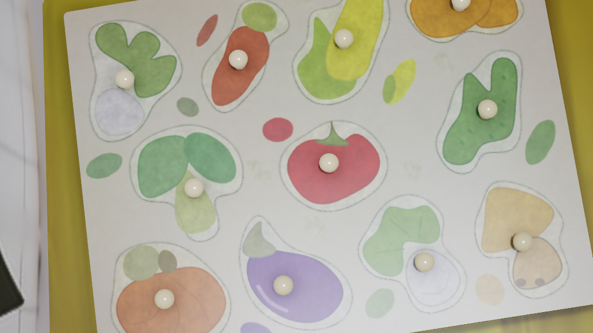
The camera sees the surface at (293, 301) at a depth of 63.7 centimetres.
The white vegetable peg puzzle at (417, 66) lies at roughly 66.5 centimetres from the camera.
From where the picture was taken, the surface at (435, 254) is about 64.0 centimetres away.
Between the white vegetable peg puzzle at (417, 66) and the surface at (237, 56), the distance is 11.0 centimetres.
Measured from the camera, the surface at (434, 197) is 64.8 centimetres away.
Going straight from the surface at (452, 88) to the surface at (201, 126) covers 15.4 centimetres.
